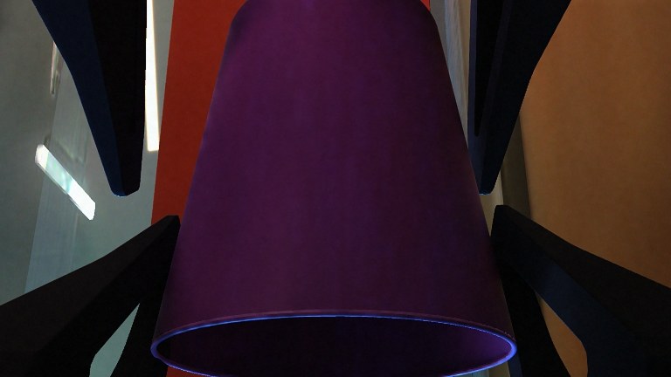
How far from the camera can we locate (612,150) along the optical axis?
1.627 ft

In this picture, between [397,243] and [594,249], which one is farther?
[594,249]

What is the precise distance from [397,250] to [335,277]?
0.013 m

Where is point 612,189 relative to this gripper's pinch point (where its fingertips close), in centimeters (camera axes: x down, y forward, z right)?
(-1.0, 32.2, 19.3)

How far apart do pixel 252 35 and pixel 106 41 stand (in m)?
0.035

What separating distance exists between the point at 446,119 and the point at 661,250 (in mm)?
320

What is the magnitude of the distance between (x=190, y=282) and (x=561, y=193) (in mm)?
520

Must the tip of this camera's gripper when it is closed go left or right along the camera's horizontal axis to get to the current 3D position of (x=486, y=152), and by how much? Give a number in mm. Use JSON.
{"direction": "right", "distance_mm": 37}

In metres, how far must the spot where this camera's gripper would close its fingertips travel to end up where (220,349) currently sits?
0.043

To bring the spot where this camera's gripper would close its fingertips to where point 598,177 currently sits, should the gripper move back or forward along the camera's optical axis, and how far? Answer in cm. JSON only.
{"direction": "forward", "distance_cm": 34.6}

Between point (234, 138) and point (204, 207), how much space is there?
0.016 metres

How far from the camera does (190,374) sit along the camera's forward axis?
69.3 centimetres

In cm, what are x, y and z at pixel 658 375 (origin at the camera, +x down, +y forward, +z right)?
(2.5, 9.6, 4.4)

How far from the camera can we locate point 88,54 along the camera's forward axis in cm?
16.0

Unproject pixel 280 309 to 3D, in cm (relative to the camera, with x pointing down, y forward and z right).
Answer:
(2.1, 12.1, -0.9)

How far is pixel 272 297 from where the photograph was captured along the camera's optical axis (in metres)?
0.122

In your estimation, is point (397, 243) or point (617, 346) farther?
point (397, 243)

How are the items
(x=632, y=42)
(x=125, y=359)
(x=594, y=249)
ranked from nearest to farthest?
(x=125, y=359) → (x=632, y=42) → (x=594, y=249)

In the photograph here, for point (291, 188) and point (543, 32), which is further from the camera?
point (543, 32)

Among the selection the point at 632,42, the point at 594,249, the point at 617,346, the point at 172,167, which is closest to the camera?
the point at 617,346

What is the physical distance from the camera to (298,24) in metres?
0.156

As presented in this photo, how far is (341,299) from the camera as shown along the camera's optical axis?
120mm

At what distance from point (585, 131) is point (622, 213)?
9.2cm

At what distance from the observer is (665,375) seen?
9.6 cm

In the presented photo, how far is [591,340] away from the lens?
4.43 inches

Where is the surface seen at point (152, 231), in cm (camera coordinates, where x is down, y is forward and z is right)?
(0.9, 15.5, -4.0)

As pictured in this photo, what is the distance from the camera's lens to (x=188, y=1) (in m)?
0.864
